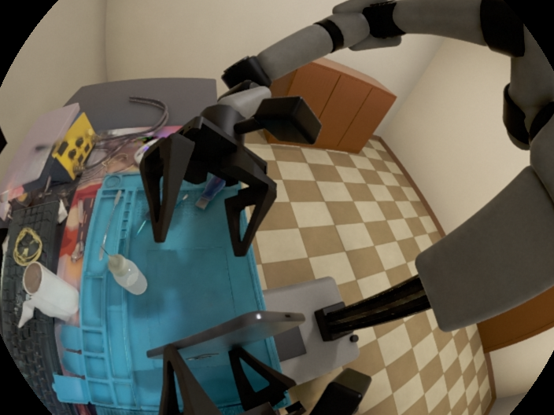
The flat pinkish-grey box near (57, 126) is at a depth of twenty-five centimetres.
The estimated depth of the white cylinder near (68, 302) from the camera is eighteen centimetres.
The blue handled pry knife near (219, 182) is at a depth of forty centimetres.
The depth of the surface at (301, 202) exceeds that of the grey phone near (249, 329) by one hundred forty centimetres.
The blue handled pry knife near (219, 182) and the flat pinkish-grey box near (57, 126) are forty centimetres apart.
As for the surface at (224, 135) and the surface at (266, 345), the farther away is the surface at (266, 345).
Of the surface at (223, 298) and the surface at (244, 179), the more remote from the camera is the surface at (223, 298).
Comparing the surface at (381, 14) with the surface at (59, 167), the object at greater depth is the surface at (59, 167).
